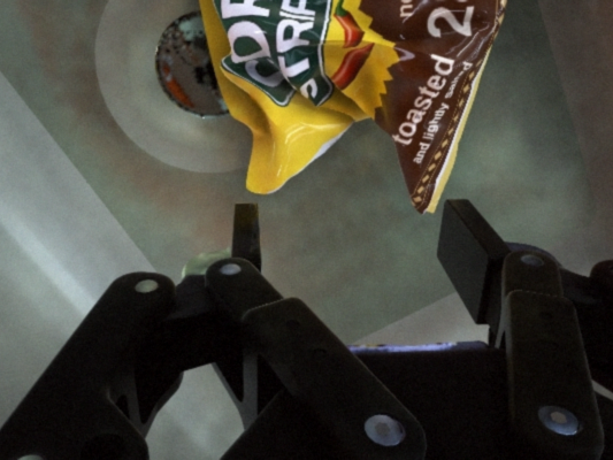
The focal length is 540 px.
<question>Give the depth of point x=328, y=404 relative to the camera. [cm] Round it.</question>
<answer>8</answer>
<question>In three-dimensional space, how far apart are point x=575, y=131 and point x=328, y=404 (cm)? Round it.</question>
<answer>23</answer>
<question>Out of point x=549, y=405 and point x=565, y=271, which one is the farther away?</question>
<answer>point x=565, y=271</answer>
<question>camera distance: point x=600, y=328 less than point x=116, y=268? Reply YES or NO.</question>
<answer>YES</answer>
